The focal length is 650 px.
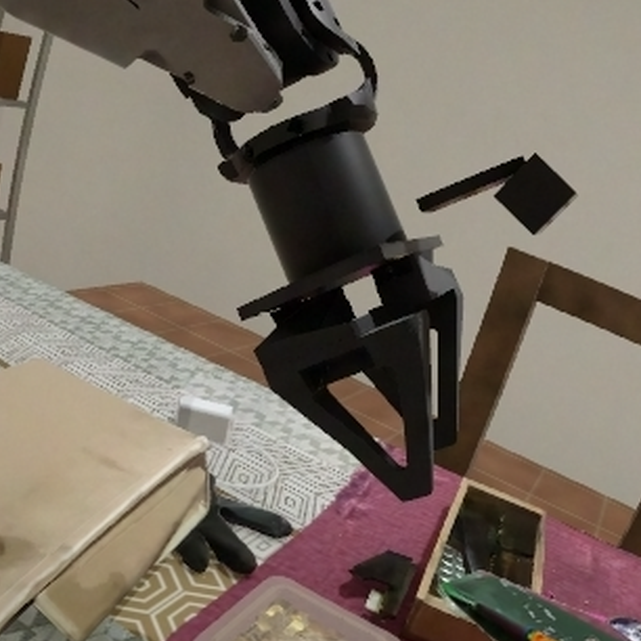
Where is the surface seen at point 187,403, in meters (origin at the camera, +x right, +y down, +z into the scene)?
(-0.138, 0.083, 0.661)

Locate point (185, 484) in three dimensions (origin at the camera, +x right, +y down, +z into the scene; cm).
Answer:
(-10.8, 12.8, 49.9)

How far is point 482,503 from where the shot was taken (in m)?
0.605

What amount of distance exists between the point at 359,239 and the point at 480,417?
722 mm

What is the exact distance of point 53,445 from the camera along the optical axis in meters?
0.457

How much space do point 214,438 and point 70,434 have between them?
0.665 ft

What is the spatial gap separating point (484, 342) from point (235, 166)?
2.276 ft

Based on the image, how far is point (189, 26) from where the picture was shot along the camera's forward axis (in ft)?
0.791

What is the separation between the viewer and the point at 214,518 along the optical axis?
0.510 meters

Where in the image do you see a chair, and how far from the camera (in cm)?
[489,365], 91.8 cm

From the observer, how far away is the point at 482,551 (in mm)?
514

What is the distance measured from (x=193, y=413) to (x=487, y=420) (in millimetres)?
467

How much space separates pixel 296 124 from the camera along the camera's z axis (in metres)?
0.267

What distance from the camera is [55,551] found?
33.5cm

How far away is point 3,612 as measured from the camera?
0.285 metres

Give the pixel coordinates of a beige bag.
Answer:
(65, 499)
